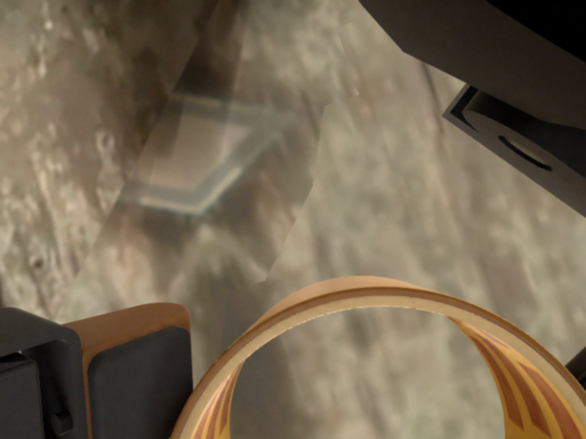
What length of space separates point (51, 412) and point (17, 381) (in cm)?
1.8

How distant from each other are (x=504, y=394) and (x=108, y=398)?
0.317 ft

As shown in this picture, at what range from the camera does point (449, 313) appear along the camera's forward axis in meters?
0.079

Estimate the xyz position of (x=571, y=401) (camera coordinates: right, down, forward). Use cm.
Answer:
(4.8, 3.1, 7.6)

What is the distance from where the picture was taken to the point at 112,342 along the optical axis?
0.271 ft

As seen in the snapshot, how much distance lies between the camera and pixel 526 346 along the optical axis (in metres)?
0.078

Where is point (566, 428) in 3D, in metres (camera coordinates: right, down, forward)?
(0.052, 0.040, 0.085)

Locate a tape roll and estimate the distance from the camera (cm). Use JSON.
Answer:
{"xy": [531, 405], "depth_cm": 10.0}

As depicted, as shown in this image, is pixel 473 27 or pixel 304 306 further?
pixel 304 306

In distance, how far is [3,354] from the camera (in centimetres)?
6.7

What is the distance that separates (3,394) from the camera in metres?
0.067

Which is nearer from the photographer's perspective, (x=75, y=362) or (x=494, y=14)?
(x=494, y=14)

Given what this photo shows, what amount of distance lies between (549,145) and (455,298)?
0.197 ft

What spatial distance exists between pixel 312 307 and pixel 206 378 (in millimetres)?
23

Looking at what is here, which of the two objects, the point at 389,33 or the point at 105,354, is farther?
the point at 105,354

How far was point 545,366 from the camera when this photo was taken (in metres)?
0.077

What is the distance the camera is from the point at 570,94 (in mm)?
18

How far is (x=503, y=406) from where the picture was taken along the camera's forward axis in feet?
0.396
